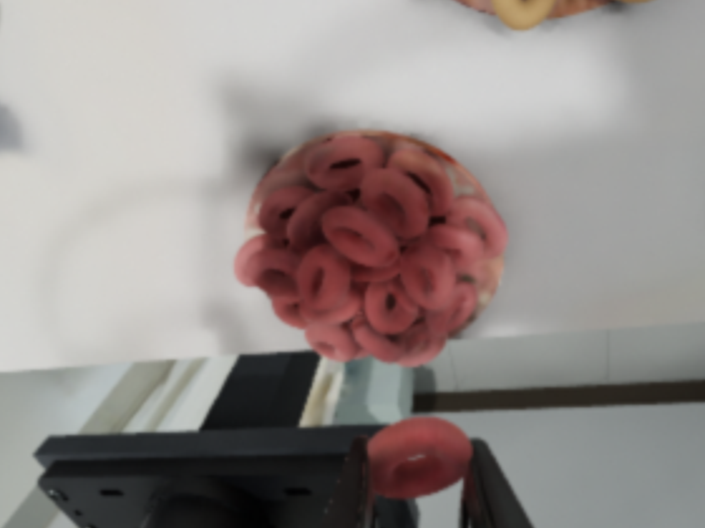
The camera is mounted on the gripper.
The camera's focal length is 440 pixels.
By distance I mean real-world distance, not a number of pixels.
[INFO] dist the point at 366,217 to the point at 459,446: 0.072 m.
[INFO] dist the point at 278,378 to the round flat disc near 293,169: 0.187 m.
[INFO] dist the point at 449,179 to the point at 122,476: 0.236 m.
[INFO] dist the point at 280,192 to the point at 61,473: 0.225 m.
